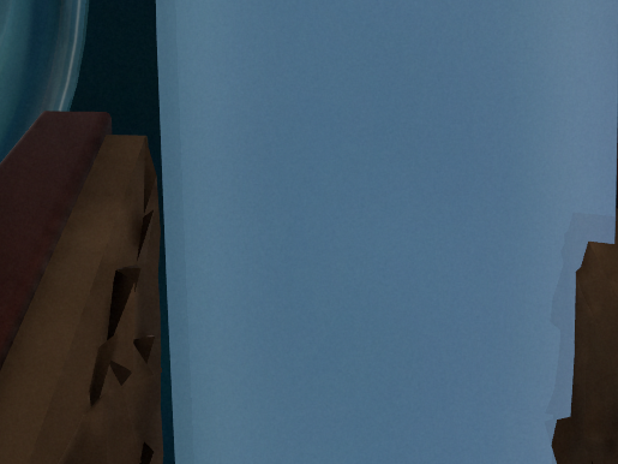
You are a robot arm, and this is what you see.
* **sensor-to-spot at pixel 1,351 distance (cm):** 4.2
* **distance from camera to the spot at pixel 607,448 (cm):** 4.8
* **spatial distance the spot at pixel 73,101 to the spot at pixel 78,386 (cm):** 17.5
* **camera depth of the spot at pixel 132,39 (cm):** 21.0
